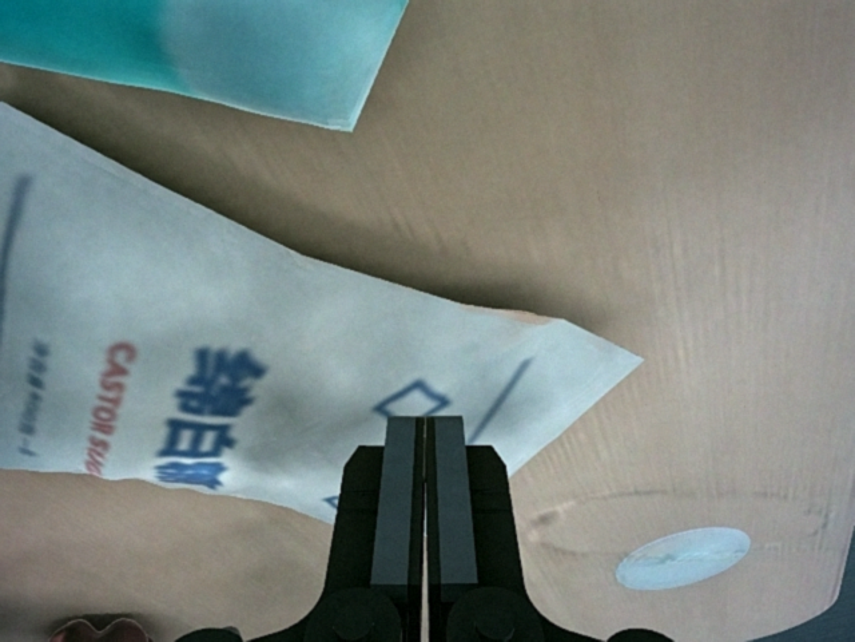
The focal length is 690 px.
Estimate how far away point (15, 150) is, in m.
0.142
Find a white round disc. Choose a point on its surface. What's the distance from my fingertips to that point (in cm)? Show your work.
Where the fingertips would meet: pixel (425, 478), depth ≈ 12.5 cm
White round disc: pixel (649, 562), depth ≈ 38.7 cm
Ahead = object depth − fingertip depth = 38.7 − 12.5 = 26.2 cm
Right of the fingertips ≈ 12.5 cm
Down from the fingertips ≈ 10.6 cm
Total distance = √(ahead² + right² + down²) = √(26.2² + 12.5² + 10.6²) = 30.9 cm
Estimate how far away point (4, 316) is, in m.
0.167
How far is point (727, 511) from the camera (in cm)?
35.6
